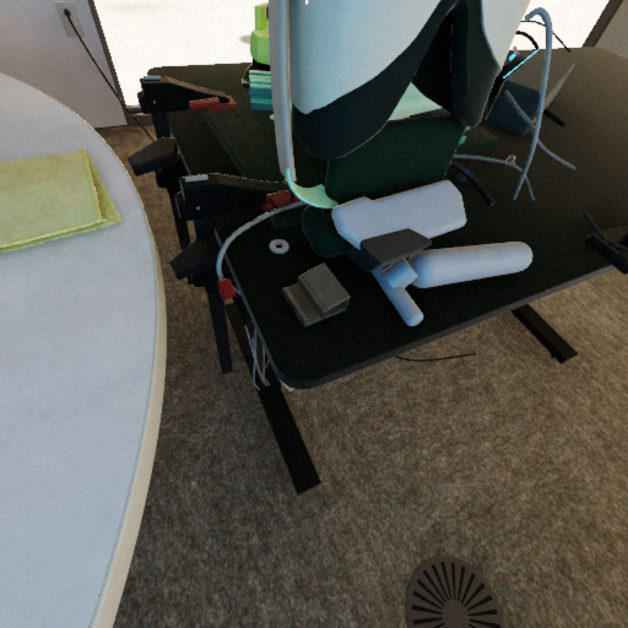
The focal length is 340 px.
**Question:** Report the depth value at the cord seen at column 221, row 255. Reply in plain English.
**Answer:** Roughly 0.303 m.

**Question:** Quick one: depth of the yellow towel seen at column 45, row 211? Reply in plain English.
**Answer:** The yellow towel seen at column 45, row 211 sits about 0.341 m away.

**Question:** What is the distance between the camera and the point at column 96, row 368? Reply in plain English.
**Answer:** Estimated at 0.262 m.

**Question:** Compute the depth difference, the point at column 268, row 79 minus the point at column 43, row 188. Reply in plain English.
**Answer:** The gap is 0.116 m.

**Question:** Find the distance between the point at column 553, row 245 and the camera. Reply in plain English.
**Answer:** Somewhere near 0.383 m.

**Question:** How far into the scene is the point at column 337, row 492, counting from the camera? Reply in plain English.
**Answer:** Depth: 0.883 m.

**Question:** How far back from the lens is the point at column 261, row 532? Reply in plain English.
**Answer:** 0.815 m from the camera.

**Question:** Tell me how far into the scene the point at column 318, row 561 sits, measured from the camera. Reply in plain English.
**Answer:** Somewhere near 0.793 m.

